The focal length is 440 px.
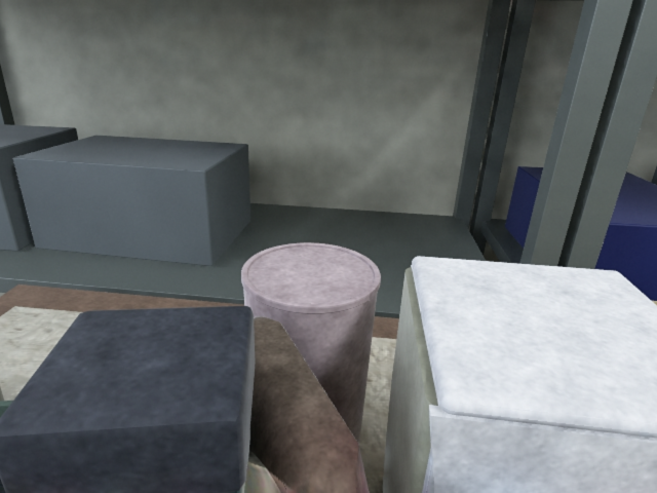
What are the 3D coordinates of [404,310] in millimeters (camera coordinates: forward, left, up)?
(233, -40, -34)

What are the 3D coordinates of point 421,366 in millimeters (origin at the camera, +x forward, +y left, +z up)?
(171, -36, -46)

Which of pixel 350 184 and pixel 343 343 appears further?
pixel 350 184

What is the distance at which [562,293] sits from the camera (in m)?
0.216

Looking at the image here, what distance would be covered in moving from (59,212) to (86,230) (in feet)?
0.164

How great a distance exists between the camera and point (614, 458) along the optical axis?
5.77 inches

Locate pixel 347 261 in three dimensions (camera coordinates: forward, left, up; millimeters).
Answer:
(304, -13, -10)

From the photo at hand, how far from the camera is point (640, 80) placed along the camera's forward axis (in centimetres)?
42.8

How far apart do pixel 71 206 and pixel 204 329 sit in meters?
0.603

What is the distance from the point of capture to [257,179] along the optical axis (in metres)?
0.951

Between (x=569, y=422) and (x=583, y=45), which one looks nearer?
(x=569, y=422)

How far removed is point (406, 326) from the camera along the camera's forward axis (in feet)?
0.734

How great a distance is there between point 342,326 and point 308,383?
6.7 cm

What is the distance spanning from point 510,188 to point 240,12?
635mm

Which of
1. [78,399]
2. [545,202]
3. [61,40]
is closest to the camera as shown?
[78,399]

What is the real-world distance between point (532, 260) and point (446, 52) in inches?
19.25

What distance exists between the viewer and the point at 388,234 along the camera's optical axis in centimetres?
81.6

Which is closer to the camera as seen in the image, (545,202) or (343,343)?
(343,343)

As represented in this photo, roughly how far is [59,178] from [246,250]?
302 mm

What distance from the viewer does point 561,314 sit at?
0.198 meters

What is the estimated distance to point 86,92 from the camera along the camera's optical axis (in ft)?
2.971

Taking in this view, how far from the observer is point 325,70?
85.1cm

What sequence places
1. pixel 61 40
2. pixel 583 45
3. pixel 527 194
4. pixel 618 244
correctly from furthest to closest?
pixel 61 40 → pixel 527 194 → pixel 618 244 → pixel 583 45
